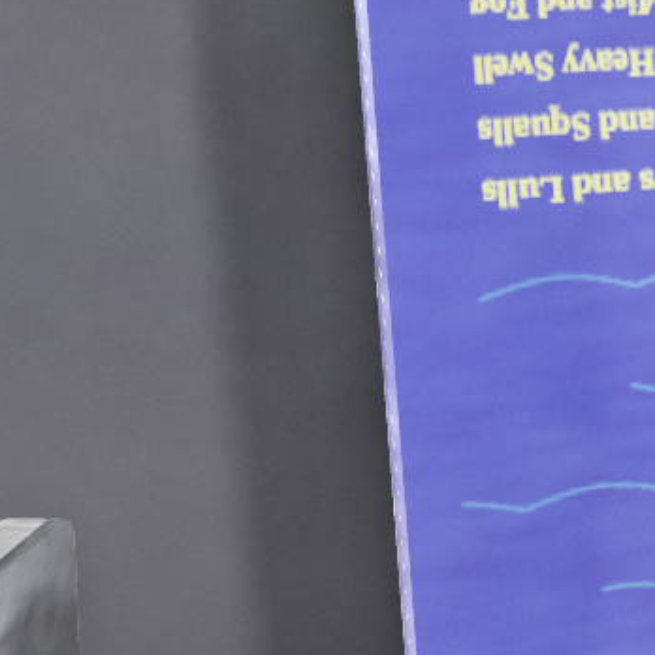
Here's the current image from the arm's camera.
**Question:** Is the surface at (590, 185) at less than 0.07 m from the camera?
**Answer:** No

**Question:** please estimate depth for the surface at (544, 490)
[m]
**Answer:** 0.101

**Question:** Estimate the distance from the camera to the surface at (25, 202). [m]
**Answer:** 0.133

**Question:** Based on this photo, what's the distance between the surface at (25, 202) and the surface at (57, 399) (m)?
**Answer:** 0.038

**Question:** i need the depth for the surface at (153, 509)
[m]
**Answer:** 0.144

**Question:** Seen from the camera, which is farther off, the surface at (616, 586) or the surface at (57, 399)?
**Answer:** surface at (57, 399)

